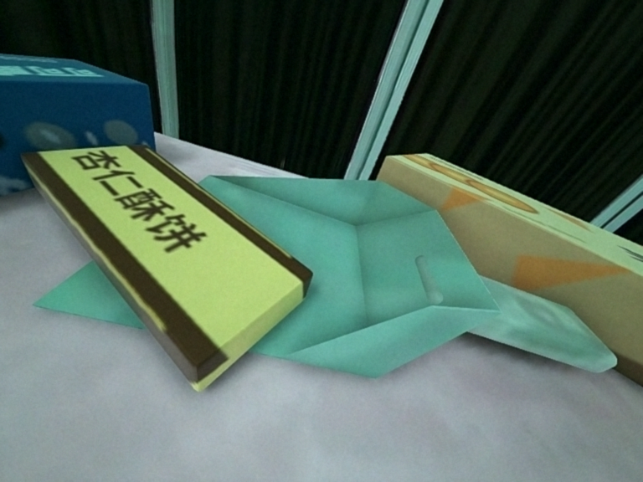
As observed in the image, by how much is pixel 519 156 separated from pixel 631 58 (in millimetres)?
169

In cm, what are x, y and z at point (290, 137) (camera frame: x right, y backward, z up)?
(-6.7, -50.5, 22.1)

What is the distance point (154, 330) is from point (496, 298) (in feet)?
0.402

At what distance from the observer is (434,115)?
0.420 m

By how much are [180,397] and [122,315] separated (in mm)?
34

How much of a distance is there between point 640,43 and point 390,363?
0.599 meters

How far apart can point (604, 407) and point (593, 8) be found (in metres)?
0.518

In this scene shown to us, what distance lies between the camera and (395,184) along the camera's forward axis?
157mm

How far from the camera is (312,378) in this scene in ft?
0.258

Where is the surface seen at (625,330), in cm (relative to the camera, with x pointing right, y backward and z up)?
(14.5, -11.2, -4.3)

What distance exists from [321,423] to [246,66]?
23.52 inches

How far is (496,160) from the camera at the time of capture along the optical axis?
0.445 meters

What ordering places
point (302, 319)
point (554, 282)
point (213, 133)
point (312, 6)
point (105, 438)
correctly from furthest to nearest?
point (213, 133) > point (312, 6) > point (554, 282) > point (302, 319) > point (105, 438)

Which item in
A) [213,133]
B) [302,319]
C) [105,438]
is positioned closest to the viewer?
[105,438]

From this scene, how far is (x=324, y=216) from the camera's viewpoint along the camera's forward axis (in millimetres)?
163

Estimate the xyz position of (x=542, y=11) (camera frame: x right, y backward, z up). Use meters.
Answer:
(0.313, -0.333, 0.325)

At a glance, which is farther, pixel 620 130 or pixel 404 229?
pixel 620 130

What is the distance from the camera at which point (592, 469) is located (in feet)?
0.260

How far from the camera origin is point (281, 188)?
0.518 feet

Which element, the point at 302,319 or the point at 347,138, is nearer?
the point at 302,319

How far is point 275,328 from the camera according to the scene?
0.284 ft

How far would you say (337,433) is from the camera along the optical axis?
0.068 metres

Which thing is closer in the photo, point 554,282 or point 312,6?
point 554,282
